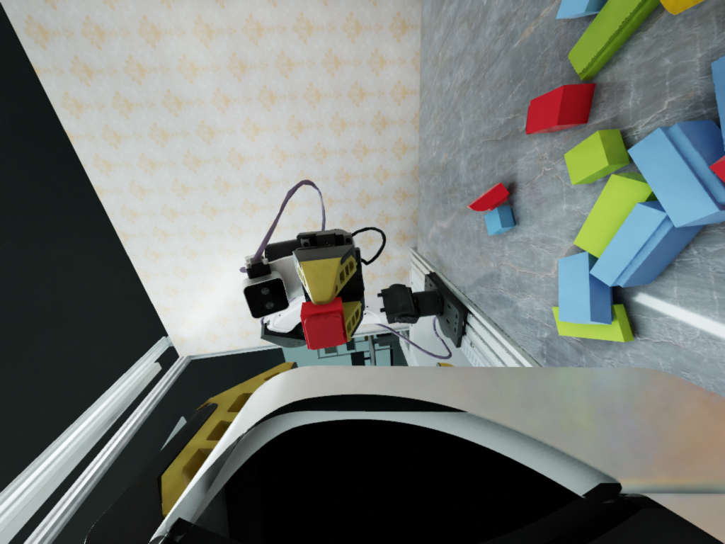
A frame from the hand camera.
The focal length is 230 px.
For the small red toy brick at column 326, row 326 and pixel column 123, row 163, whose distance to the camera is larger? Answer: pixel column 123, row 163
What depth does the camera see the small green toy brick at column 591, row 156 at? Answer: 20.1 centimetres
Depth-wise, which is further back, pixel column 205, row 117 or the long blue toy brick at column 645, row 230? Answer: pixel column 205, row 117
In this image, is pixel column 704, row 304 over 30 centimetres away from the camera? True or false? Answer: false
Let me know whether pixel column 668, row 42 is farther from the camera than 10 centimetres. True or false? Answer: true
what's the real distance the small green toy brick at column 591, row 156 to the long blue toy brick at column 645, row 230 Answer: 7.8 centimetres
How far away does pixel column 360, row 11 sit from the point where this was shot? Answer: 59.4 centimetres
So how far away from us is pixel column 583, row 1 in this picture? Answer: 19.2 centimetres
